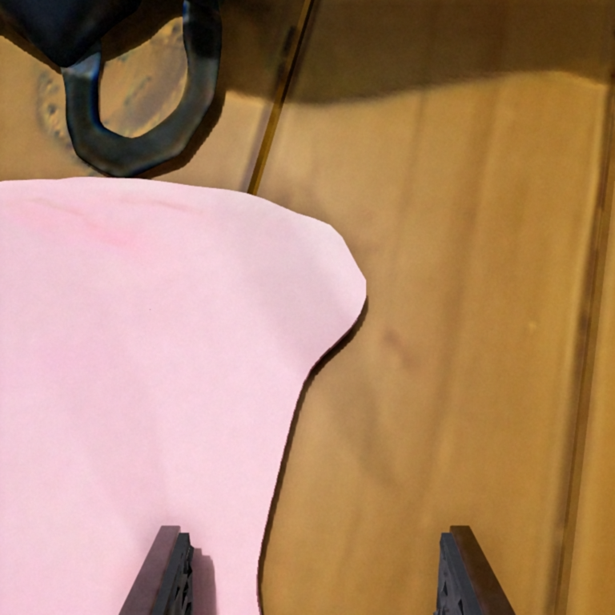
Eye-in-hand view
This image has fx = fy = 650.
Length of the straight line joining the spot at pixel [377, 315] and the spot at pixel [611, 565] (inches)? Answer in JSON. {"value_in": 3.2}
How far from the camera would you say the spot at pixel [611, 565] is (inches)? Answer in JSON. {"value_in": 6.1}
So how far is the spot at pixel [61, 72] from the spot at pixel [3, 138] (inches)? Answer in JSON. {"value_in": 1.0}
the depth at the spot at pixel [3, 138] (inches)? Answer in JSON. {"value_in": 7.4}
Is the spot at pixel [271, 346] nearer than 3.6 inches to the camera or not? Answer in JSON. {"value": false}
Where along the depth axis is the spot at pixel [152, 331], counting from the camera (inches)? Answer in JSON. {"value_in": 6.3}
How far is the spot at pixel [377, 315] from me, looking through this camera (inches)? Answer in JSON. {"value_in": 6.8}
